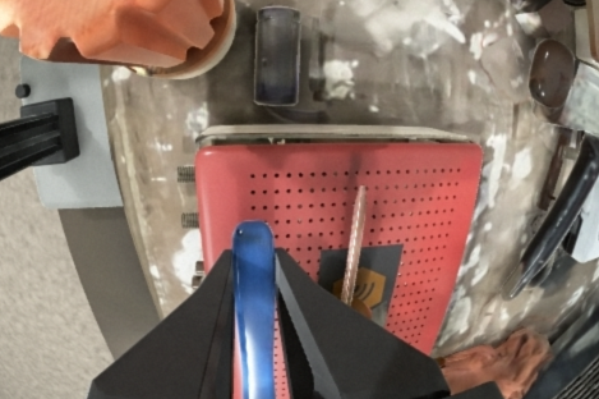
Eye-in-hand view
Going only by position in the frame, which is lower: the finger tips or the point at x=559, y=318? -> the point at x=559, y=318
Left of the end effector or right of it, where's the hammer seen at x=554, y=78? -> right
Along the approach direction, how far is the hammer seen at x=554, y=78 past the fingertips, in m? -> 0.058
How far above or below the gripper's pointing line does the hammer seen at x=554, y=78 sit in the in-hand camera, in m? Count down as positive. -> -0.070
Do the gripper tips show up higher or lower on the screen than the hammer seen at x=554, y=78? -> lower
